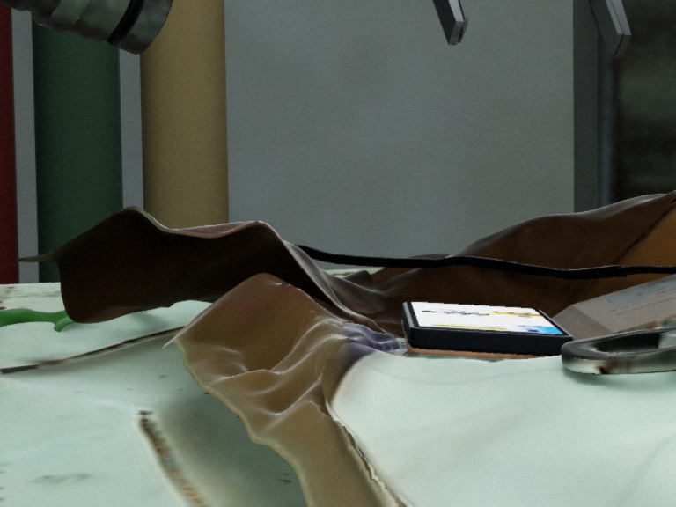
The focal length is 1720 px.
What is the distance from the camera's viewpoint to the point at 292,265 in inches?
38.54

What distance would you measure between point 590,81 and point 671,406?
73.9 cm

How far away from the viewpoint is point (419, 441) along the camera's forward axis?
2.195 ft

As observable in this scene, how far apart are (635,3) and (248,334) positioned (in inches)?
23.14

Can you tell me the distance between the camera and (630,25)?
1327 millimetres

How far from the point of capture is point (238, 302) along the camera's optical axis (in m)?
0.876

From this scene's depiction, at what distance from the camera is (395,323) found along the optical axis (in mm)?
964

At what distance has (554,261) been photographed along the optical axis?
100.6 cm

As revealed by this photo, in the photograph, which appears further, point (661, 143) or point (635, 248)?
point (661, 143)

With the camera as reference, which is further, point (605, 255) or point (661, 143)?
point (661, 143)

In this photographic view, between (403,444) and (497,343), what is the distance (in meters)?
0.149

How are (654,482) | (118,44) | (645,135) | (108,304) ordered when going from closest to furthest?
(654,482)
(108,304)
(118,44)
(645,135)

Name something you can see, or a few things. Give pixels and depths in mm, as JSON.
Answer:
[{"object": "green cloth scrap", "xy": [29, 313], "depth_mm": 1076}, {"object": "black scissors", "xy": [646, 356], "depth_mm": 688}]

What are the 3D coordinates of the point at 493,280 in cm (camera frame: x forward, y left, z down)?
(100.2, -9.0, 1.6)

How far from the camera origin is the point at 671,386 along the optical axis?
695 mm

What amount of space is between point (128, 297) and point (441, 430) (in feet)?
1.088

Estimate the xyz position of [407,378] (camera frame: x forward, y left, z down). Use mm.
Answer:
(749, -30, 54)

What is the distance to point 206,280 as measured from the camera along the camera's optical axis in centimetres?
96.2
